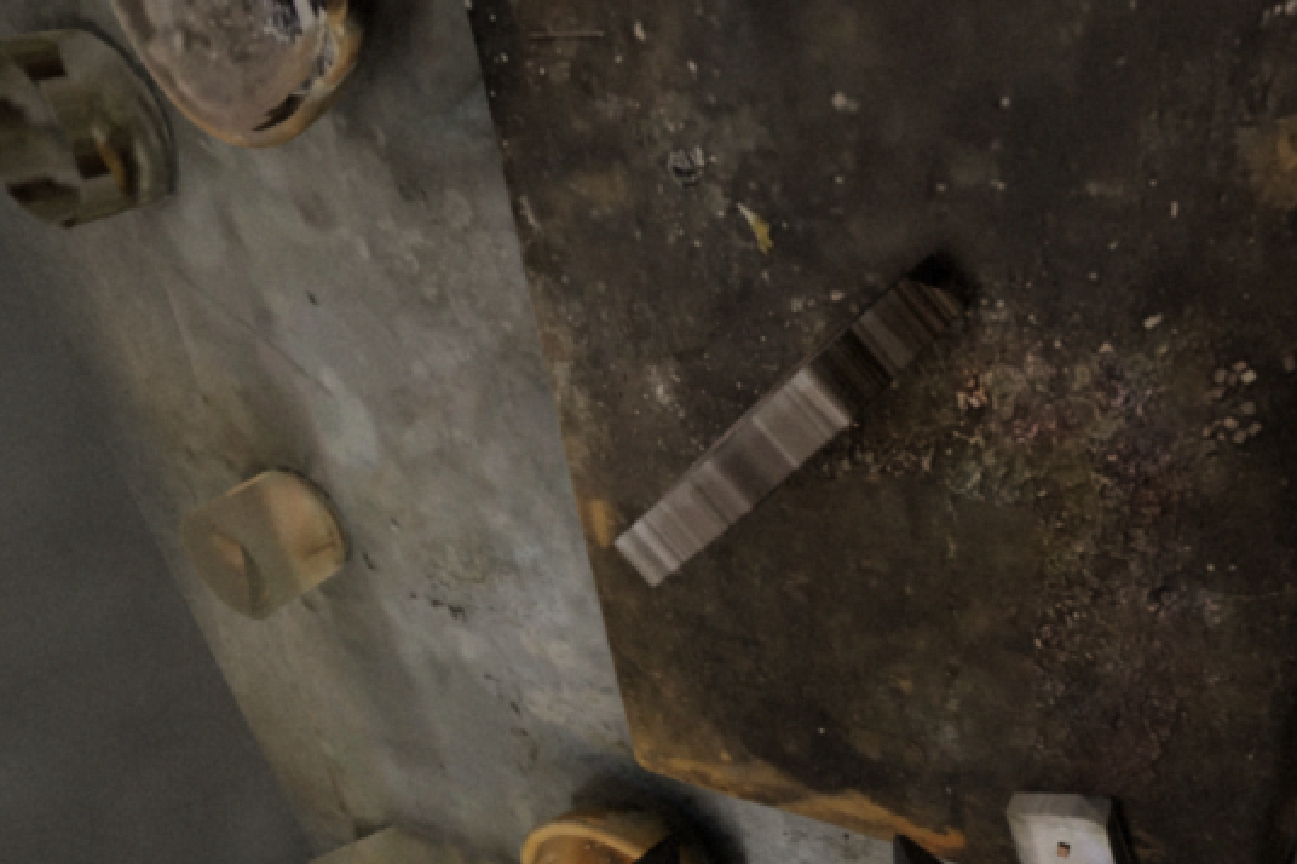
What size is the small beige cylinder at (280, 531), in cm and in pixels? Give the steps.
Real size ≈ 6.7 cm
Endpoints: (200, 580), (329, 503)
Size in pixels = √((329 − 200)² + (580 − 503)²) = 150 px
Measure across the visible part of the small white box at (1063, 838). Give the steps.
Real size ≈ 3.0 cm
Endpoints: (1014, 838), (1122, 838)
Size in pixels = 1122 − 1014 = 108 px
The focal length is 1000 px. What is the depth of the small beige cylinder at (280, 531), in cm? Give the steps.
Distance = focal length × real size ÷ size in pixels = 1000 × 6.7 ÷ 150 = 44.7 cm
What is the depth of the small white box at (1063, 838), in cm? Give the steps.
Distance = focal length × real size ÷ size in pixels = 1000 × 3.0 ÷ 108 = 27.8 cm
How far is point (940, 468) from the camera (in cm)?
24.7
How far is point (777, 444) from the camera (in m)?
0.199
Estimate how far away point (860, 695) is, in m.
0.298
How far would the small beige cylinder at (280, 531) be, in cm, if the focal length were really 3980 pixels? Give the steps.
Distance = focal length × real size ÷ size in pixels = 3980 × 6.7 ÷ 150 = 177.8 cm
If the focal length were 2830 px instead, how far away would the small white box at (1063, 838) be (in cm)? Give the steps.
Distance = focal length × real size ÷ size in pixels = 2830 × 3.0 ÷ 108 = 78.6 cm
